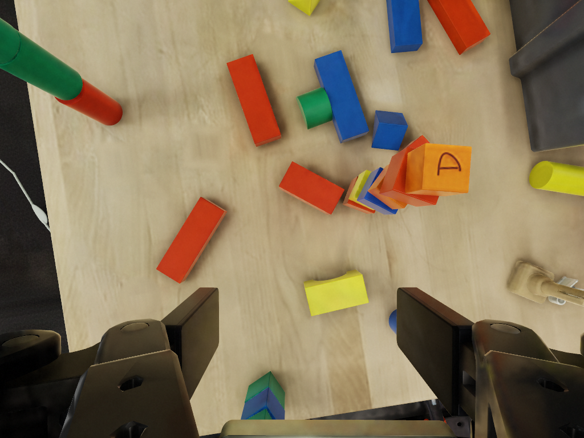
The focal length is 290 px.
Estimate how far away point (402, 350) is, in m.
0.101
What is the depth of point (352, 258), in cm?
32.2
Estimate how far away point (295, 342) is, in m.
0.322
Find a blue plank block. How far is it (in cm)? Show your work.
Location: (349, 125)
Edge pixels: (326, 55), (355, 138)
Size in pixels = √((355 − 326)² + (138 − 55)²) = 88 px
Real size ≈ 9.2 cm
Distance = focal length × real size ÷ size in pixels = 290 × 9.2 ÷ 88 = 30.3 cm
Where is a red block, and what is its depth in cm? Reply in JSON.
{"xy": [450, 11], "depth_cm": 30.7}
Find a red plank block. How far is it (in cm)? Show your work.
Location: (250, 81)
Edge pixels: (239, 58), (268, 142)
Size in pixels = √((268 − 239)² + (142 − 58)²) = 89 px
Real size ≈ 9.3 cm
Distance = focal length × real size ÷ size in pixels = 290 × 9.3 ÷ 89 = 30.3 cm
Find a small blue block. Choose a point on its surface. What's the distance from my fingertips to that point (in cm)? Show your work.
Where the fingertips would meet: at (307, 310), depth ≈ 11.2 cm
Small blue block: at (393, 133), depth ≈ 30.6 cm
Ahead = object depth − fingertip depth = 30.6 − 11.2 = 19.4 cm
Right of the fingertips ≈ 10.1 cm
Down from the fingertips ≈ -12.6 cm
Straight-line distance = √(ahead² + right² + down²) = √(19.4² + 10.1² + (-12.6)²) = 25.2 cm
